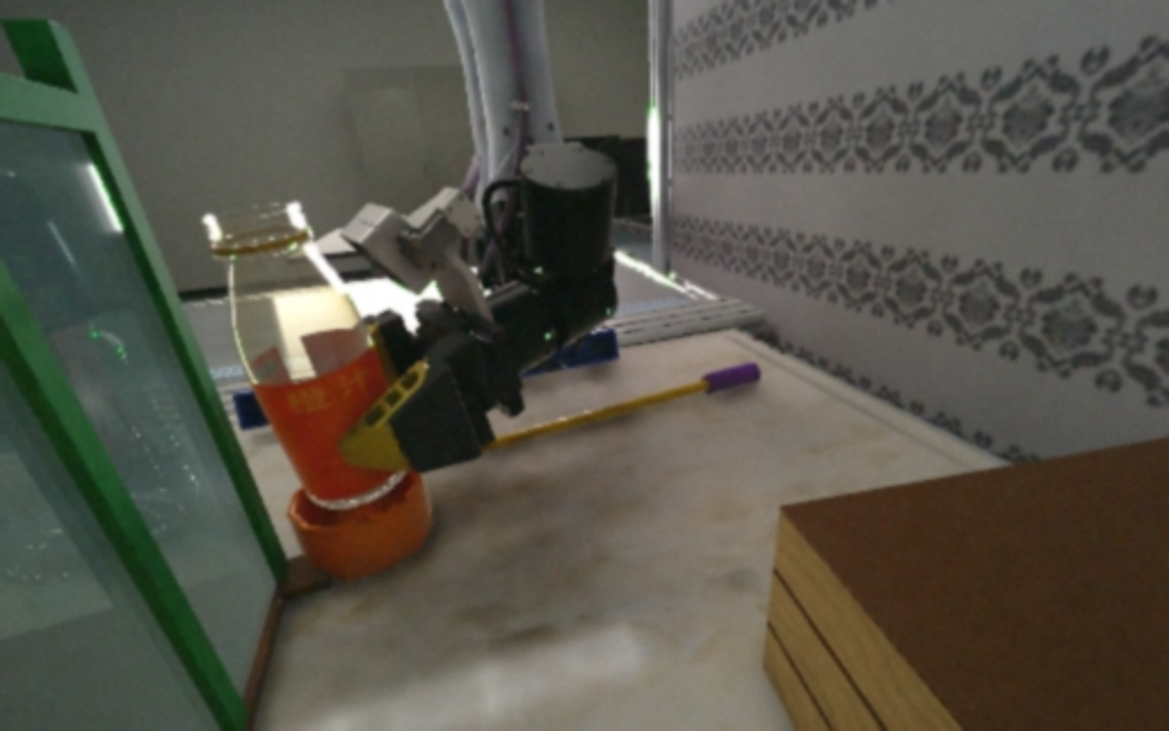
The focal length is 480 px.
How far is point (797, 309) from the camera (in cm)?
57.7
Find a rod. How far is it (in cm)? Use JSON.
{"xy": [727, 375], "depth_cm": 42.2}
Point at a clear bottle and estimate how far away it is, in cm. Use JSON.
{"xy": [275, 275], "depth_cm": 20.6}
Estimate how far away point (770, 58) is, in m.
0.546
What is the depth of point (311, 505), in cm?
28.1
